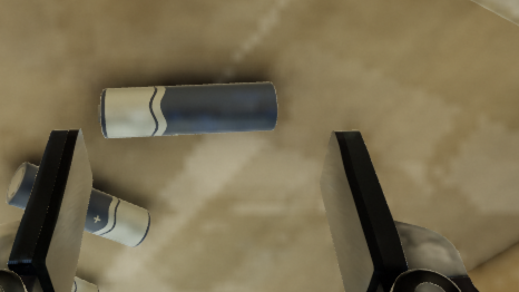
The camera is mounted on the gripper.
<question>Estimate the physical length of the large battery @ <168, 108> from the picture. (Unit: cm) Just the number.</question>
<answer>4.9</answer>
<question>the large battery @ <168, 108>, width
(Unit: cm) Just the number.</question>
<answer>1.4</answer>
